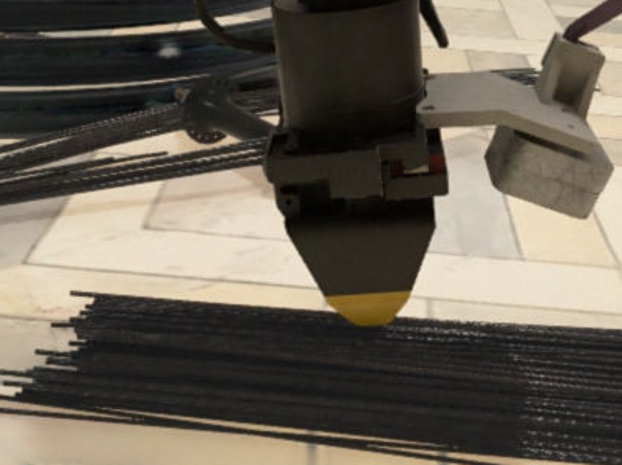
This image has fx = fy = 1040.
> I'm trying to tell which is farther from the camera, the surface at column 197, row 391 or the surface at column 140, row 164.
The surface at column 140, row 164
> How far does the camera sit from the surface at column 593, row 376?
456 mm
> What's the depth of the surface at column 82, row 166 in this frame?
622 mm
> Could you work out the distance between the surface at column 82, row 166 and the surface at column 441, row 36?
276 mm
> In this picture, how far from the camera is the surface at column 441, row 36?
426 mm
